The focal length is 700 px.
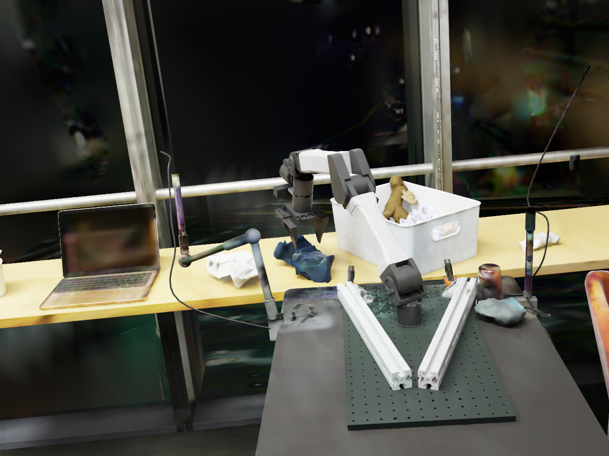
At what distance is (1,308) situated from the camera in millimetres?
1983

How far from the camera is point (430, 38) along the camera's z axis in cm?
220.8

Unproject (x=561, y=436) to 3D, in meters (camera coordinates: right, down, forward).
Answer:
(0.445, 0.362, 1.206)

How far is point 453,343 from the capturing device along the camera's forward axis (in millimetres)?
1484

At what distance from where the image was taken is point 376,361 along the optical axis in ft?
4.80

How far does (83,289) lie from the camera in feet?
6.66

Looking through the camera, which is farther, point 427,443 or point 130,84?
point 130,84

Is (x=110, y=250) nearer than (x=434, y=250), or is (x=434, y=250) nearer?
(x=434, y=250)

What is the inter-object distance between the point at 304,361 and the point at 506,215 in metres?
1.12

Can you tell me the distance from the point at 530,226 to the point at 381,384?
1.809ft

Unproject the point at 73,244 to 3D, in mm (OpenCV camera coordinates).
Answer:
(-711, 52, 2144)

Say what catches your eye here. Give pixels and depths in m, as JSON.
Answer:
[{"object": "brown plush toy", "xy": [397, 187], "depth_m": 2.237}, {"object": "dark navy cloth", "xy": [302, 258], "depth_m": 1.993}, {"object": "laptop", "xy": [91, 252], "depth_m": 2.142}, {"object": "white cloth", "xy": [241, 260], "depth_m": 1.953}]

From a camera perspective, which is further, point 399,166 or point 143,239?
point 399,166

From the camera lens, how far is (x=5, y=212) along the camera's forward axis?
235.5 centimetres

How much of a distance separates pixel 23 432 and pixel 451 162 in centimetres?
189.3

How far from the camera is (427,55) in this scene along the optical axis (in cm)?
227.7

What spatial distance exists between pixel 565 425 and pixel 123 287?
1.28 meters

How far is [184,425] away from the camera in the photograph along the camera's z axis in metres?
2.62
